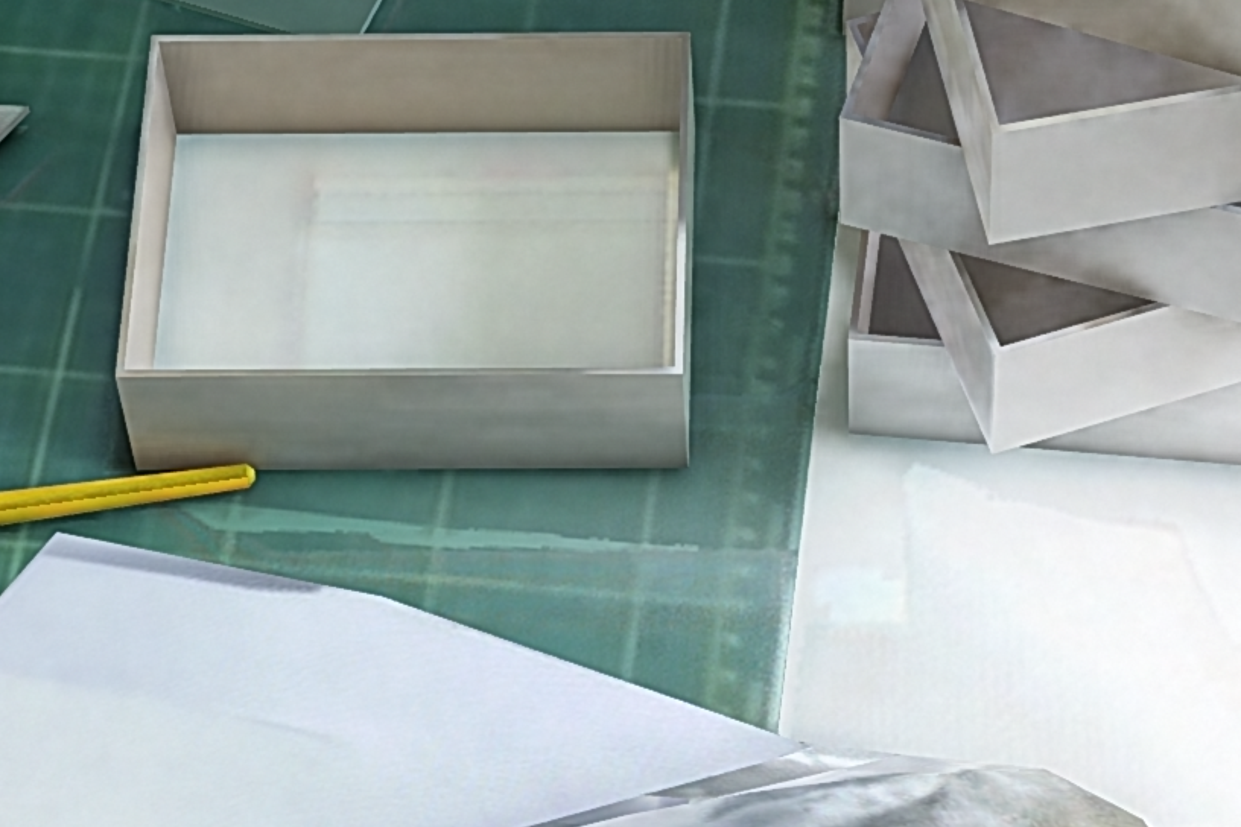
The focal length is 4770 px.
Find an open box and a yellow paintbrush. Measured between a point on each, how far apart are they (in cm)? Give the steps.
Open box: at (467, 312), depth ≈ 117.9 cm
Yellow paintbrush: at (186, 485), depth ≈ 114.6 cm
Difference in the image plane ≈ 7.8 cm
Depth difference = 117.9 − 114.6 = 3.3 cm
Straight-line distance = √(difference in the image plane² + depth difference²) = √(7.8² + 3.3²) = 8.5 cm
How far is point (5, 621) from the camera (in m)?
1.06
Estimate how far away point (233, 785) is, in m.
1.02
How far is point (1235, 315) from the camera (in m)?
1.08
